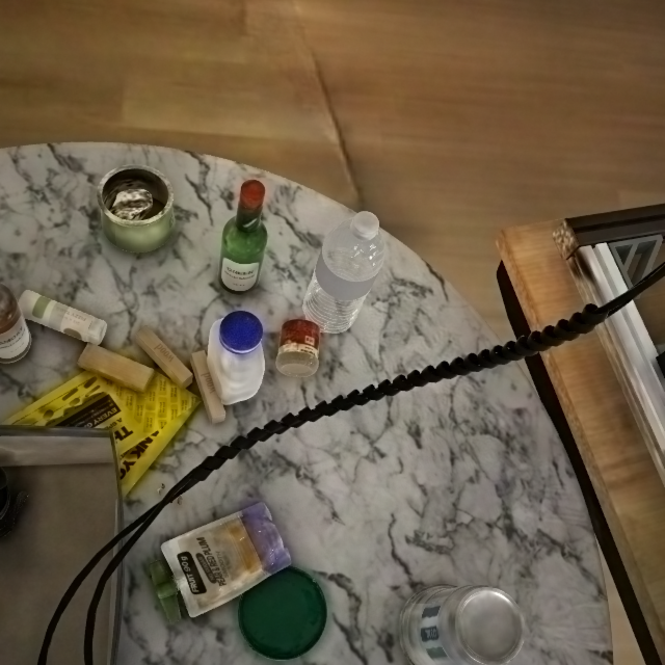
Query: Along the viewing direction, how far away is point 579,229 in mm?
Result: 926
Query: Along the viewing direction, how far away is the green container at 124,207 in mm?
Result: 855
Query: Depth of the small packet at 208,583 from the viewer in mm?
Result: 742
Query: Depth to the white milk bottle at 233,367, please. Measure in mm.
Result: 742
